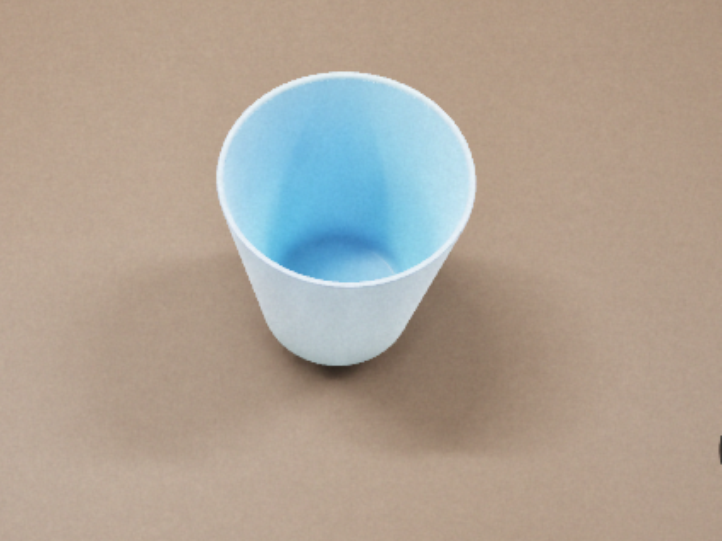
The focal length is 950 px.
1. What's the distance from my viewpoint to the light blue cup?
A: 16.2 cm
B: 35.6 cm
B: 35.6 cm
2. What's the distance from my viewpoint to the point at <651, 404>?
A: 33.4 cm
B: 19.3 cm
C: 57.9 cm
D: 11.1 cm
A: 33.4 cm
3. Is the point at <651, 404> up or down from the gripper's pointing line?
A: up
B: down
B: down
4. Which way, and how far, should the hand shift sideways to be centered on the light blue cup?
right 1.9 cm
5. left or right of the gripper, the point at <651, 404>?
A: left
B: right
B: right
